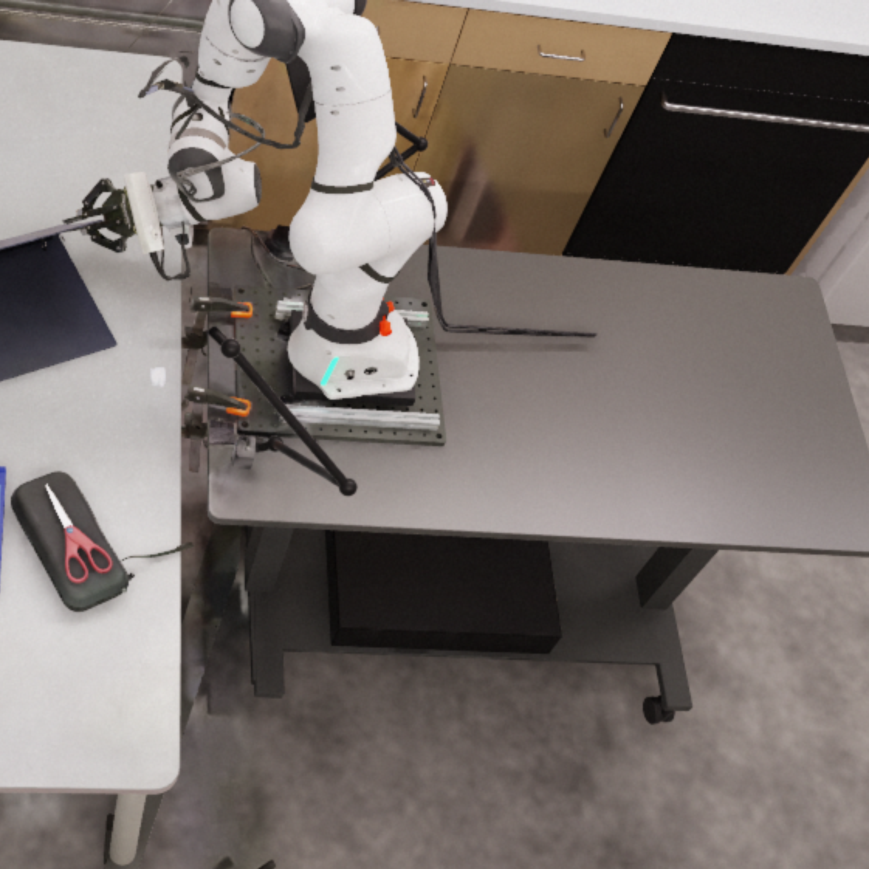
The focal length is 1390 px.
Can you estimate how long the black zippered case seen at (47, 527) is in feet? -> roughly 0.8 feet
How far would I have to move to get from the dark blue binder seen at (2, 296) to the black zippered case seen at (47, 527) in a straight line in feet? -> roughly 1.6 feet
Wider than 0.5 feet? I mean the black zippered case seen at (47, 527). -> no
